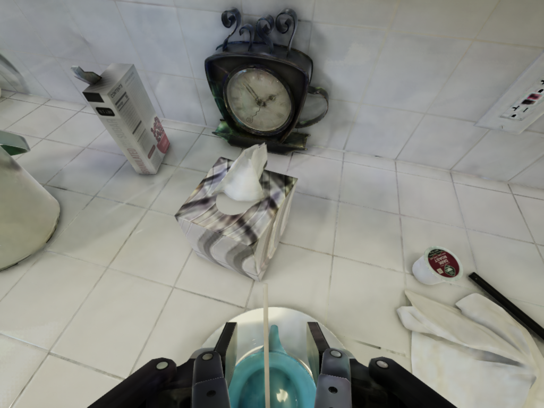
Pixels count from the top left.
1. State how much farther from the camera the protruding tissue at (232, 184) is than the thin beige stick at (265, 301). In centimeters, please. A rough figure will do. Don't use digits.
three centimetres
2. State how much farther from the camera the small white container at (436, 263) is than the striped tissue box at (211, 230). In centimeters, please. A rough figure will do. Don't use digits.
seven centimetres
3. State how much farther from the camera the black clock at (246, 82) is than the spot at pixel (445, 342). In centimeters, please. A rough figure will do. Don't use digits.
nine centimetres
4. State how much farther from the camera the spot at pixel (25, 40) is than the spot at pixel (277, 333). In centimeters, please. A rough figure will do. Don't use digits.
twenty-four centimetres
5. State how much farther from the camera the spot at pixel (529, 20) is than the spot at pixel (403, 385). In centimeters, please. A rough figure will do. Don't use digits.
nineteen centimetres
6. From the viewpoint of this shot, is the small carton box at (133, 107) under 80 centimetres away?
yes
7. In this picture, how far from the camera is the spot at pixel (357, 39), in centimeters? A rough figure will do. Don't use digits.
thirty-three centimetres
